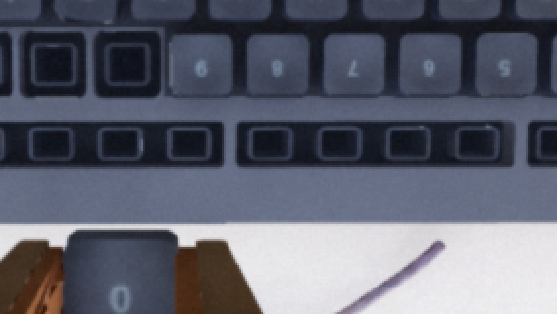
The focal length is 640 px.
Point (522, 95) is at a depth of 18 cm.
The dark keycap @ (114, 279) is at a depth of 9 cm.
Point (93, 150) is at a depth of 17 cm.
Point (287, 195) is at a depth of 17 cm.
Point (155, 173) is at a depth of 17 cm.
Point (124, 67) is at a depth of 17 cm.
